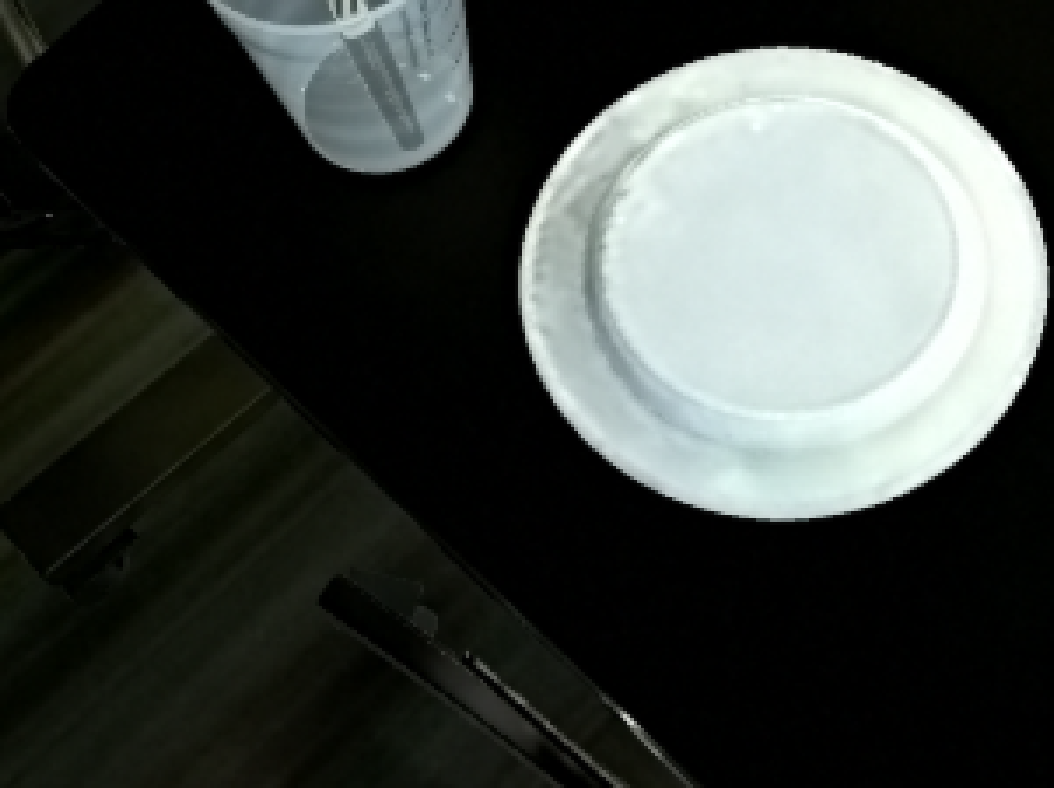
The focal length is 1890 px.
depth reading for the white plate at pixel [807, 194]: 69 cm
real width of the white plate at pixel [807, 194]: 19 cm
